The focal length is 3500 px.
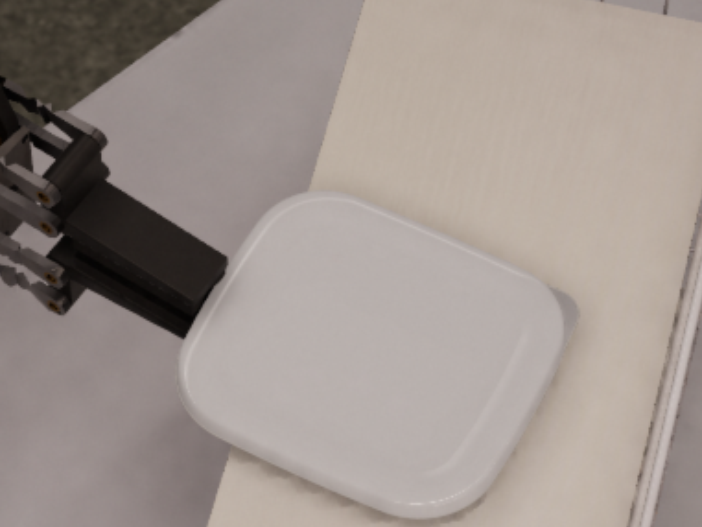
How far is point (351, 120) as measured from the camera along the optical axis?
4.412 feet

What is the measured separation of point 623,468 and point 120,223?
203 millimetres

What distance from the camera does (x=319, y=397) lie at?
4.132ft

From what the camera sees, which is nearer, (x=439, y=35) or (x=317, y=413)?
(x=317, y=413)

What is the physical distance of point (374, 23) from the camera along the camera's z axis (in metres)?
1.370

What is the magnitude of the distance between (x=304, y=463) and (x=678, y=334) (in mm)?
154

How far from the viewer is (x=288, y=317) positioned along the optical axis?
127.7cm

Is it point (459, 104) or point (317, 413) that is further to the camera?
point (459, 104)

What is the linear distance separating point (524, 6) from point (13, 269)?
0.227 m

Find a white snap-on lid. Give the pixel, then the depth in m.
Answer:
(374,360), 1.268 m

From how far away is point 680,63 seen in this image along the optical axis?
136.3 centimetres

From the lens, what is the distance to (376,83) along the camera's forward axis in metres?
1.354

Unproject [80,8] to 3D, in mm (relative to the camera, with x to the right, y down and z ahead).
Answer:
(-186, -176, 2410)

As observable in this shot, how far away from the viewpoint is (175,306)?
4.189ft

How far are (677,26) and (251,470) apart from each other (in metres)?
0.260

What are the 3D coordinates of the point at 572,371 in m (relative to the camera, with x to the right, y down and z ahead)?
(0.081, 0.040, 1.286)

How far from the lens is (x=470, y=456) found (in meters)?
1.245

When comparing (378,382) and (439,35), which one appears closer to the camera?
(378,382)
